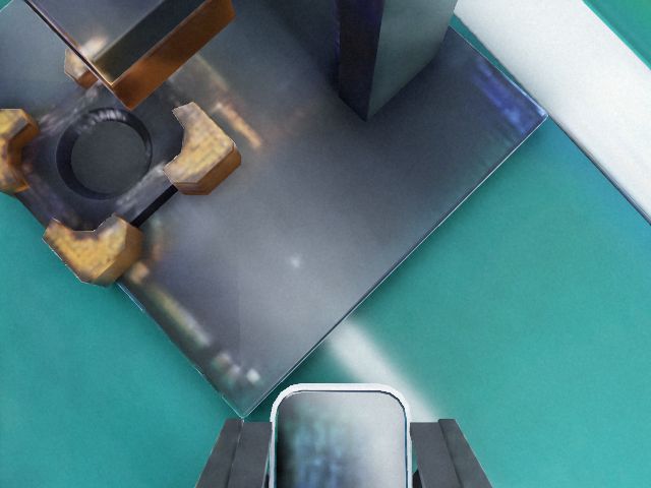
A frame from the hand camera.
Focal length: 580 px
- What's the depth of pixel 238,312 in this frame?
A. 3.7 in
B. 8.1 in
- B. 8.1 in
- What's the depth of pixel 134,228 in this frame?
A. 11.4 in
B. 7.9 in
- B. 7.9 in
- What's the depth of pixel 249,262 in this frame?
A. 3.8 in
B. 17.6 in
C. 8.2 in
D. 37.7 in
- C. 8.2 in
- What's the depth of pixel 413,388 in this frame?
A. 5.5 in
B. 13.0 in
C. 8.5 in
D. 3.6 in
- C. 8.5 in
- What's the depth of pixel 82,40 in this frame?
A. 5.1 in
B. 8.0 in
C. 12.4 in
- A. 5.1 in
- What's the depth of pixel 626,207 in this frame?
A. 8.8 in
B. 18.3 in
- A. 8.8 in
